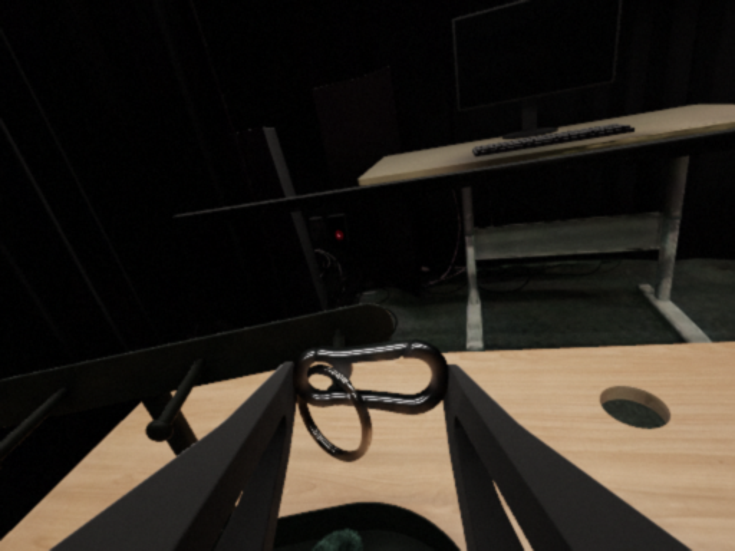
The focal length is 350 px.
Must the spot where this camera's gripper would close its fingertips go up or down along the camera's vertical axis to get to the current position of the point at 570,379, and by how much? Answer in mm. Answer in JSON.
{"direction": "down", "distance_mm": 72}

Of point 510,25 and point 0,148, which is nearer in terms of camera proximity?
point 0,148

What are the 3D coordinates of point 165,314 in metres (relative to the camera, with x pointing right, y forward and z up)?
(-0.853, 1.473, -0.167)

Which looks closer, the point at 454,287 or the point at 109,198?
the point at 109,198

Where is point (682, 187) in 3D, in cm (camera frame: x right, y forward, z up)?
(115.0, 127.2, 32.2)

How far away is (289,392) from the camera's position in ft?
0.327

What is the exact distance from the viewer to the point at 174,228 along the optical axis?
1222 millimetres

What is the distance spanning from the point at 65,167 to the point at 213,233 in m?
0.524

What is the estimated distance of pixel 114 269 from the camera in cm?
128.1

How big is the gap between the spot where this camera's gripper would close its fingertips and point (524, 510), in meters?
0.058

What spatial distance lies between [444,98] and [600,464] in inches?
71.20

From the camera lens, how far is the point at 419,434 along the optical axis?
1.058 ft

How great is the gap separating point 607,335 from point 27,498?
197.4 cm

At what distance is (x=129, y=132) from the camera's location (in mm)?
1080

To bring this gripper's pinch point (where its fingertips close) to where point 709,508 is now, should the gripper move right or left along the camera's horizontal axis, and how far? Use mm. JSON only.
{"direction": "right", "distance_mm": 223}

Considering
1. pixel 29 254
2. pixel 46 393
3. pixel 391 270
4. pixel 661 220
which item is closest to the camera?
pixel 46 393

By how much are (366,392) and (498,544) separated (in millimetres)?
48

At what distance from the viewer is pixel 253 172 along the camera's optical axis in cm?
139.1

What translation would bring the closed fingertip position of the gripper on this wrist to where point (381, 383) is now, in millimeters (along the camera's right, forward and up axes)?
(15, 285, -90)

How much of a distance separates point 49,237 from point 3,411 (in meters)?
1.237

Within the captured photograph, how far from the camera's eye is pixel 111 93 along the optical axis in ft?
3.379

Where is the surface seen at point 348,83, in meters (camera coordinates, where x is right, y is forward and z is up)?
(-0.091, 1.643, 0.904)

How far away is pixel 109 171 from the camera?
126.6cm

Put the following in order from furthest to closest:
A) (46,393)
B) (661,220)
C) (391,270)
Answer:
(391,270)
(661,220)
(46,393)

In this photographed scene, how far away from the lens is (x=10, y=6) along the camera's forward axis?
3.404ft

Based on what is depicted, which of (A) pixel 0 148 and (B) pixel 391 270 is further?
(B) pixel 391 270

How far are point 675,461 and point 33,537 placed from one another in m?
0.526
